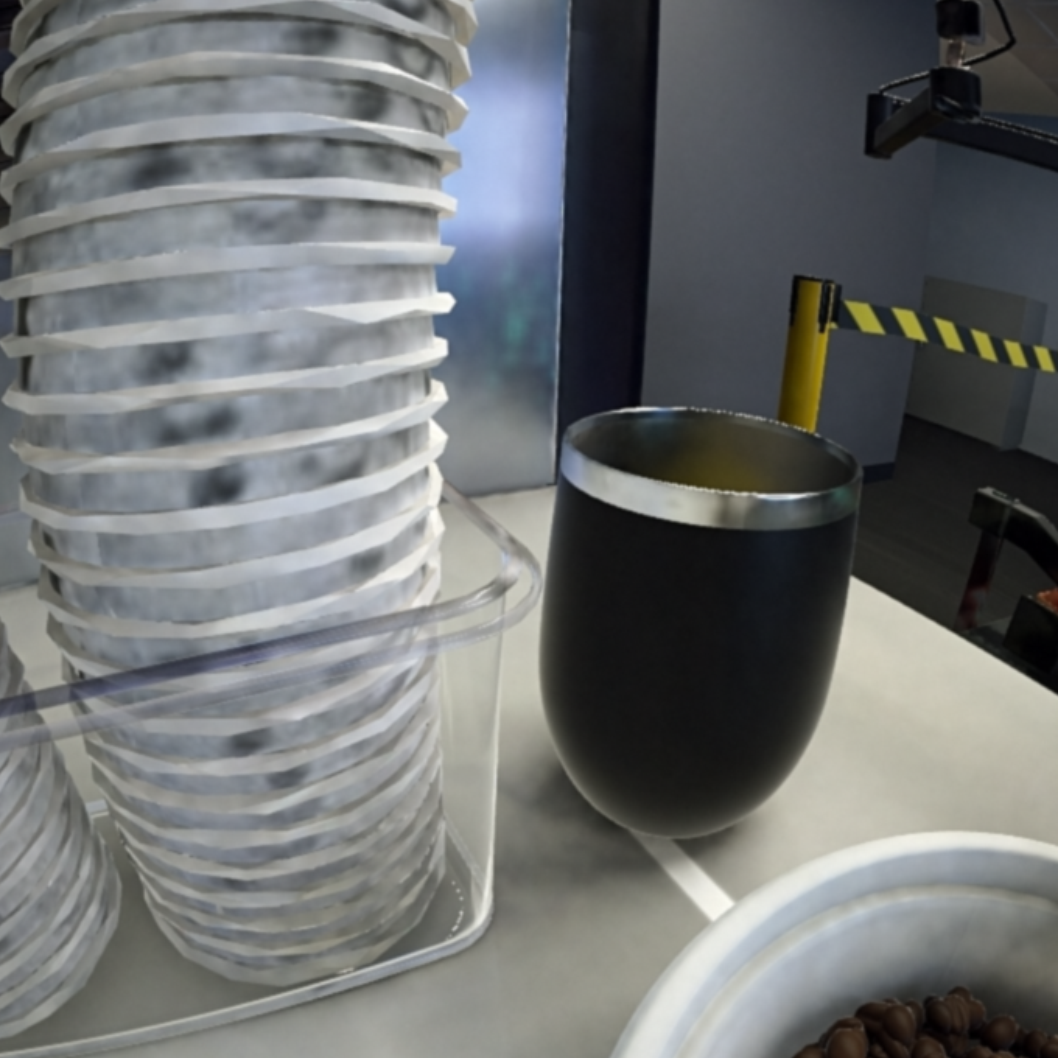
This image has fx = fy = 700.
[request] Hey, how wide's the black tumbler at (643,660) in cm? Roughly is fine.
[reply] 8
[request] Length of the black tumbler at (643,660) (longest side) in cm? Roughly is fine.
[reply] 13
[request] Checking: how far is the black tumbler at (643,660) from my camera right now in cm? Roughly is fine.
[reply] 16
